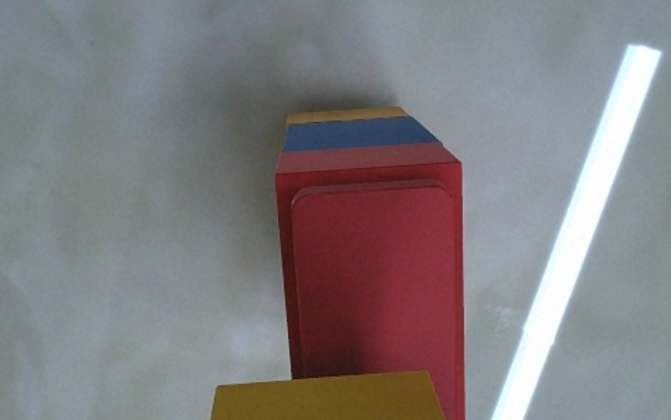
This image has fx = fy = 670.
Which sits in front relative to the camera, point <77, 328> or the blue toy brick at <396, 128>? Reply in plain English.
That would be the blue toy brick at <396, 128>.
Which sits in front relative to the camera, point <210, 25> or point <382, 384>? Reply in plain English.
That would be point <382, 384>.
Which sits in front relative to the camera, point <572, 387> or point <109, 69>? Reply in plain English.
That would be point <109, 69>.
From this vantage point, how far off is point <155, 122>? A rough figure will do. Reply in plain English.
The depth is 7 in.
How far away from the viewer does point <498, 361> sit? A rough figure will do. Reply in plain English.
Somewhere near 8 in.
